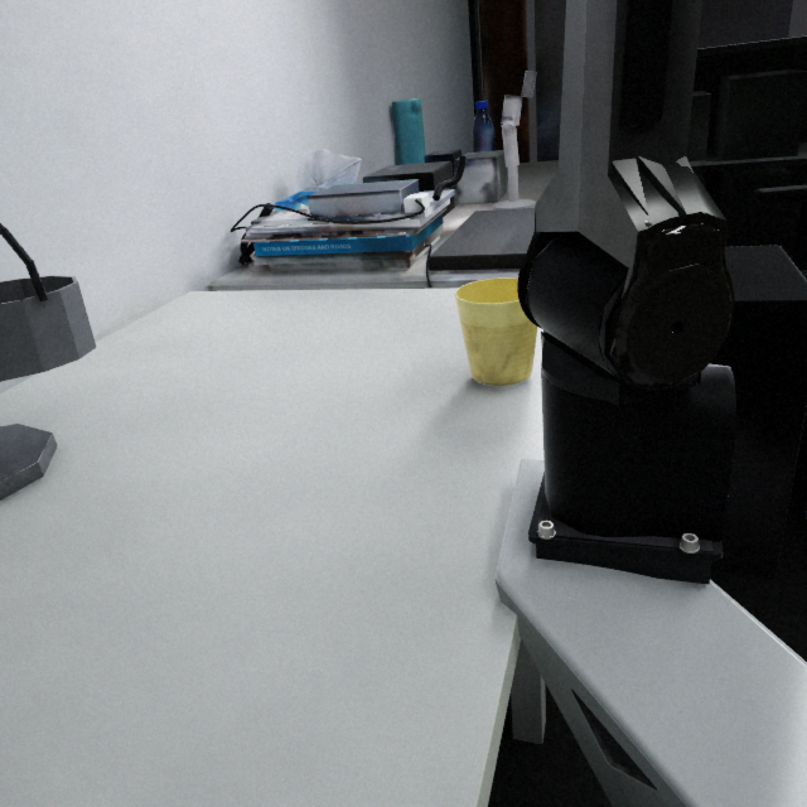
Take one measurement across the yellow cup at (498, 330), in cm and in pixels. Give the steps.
True span ~ 10.4 cm
Edge pixels: (488, 278), (510, 384)
Span in pixels = sqrt((510 - 488)**2 + (384 - 278)**2) = 108 px
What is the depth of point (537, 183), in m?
1.620
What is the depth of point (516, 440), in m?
0.511
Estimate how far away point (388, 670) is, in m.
0.324
